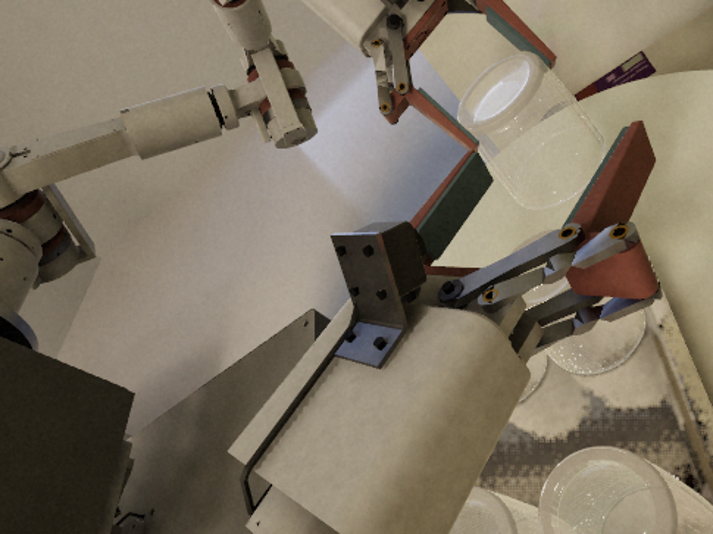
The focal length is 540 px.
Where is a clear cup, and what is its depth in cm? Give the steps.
Location: (568, 149)
Opposite edges: (483, 71), (578, 192)
Apparent span = √((578 − 483)² + (192 − 71)²) = 154 px
Real span ≈ 11.6 cm
Depth = focal length × real span ÷ apparent span = 540 × 11.6 ÷ 154 = 40.7 cm
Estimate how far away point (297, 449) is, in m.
0.179
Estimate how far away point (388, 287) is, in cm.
18.3
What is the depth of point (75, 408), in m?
0.575
